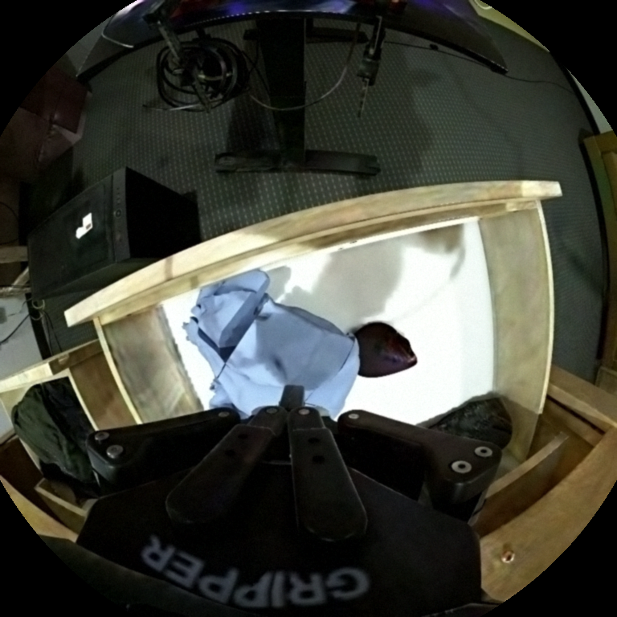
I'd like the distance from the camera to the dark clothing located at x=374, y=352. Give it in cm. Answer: 32.5 centimeters
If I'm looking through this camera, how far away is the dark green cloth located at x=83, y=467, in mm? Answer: 290 millimeters
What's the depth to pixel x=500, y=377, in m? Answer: 0.365 meters
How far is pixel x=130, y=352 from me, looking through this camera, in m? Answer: 0.260 meters
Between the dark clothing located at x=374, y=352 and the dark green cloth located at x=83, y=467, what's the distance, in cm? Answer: 66.4 centimeters
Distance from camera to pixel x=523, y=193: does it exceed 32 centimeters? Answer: nope
